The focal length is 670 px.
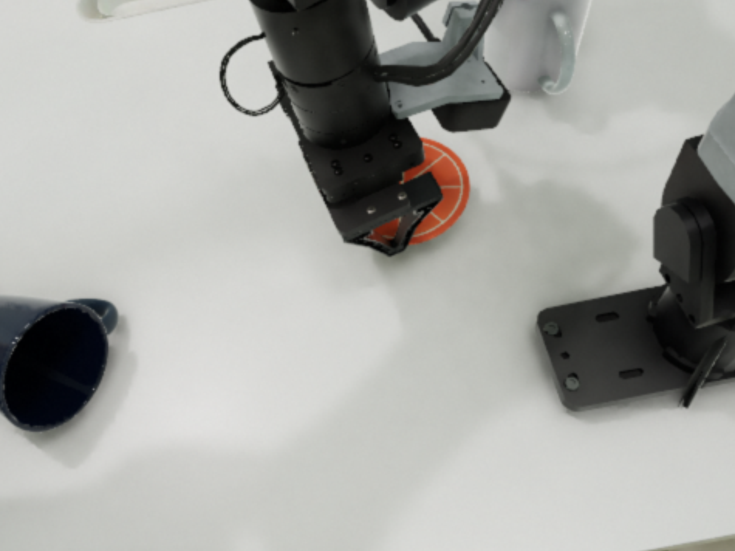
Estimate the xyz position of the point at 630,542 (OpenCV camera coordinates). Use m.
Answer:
(0.153, 0.155, 0.397)

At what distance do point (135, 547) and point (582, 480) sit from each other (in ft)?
0.92

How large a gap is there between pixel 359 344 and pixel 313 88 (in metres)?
0.19

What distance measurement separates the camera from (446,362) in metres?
0.46

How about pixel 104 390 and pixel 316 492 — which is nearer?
pixel 316 492

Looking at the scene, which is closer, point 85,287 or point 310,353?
point 310,353

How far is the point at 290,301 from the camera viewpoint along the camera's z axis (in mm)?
491

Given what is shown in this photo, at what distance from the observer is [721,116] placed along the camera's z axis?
0.32 metres

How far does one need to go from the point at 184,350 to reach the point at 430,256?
19.4cm

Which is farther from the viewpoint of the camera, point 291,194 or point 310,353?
point 291,194

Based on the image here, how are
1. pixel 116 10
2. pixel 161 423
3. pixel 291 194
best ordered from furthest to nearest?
pixel 116 10 > pixel 291 194 > pixel 161 423

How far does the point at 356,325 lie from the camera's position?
0.48 m

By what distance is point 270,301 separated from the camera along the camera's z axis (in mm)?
492

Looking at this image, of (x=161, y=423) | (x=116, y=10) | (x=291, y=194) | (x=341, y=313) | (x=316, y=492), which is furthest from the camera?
(x=116, y=10)

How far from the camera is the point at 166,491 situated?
0.43m

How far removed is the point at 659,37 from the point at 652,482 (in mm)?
385

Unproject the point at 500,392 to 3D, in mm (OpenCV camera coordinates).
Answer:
(88, 77, 447)

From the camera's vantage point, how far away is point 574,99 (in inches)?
22.27

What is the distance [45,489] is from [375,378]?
23.3 centimetres

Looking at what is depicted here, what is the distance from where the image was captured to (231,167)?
1.830 ft

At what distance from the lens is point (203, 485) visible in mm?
429

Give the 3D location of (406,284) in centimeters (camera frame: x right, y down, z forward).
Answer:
(2.8, 0.6, 49.1)

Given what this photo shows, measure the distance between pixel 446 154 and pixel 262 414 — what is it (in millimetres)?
237
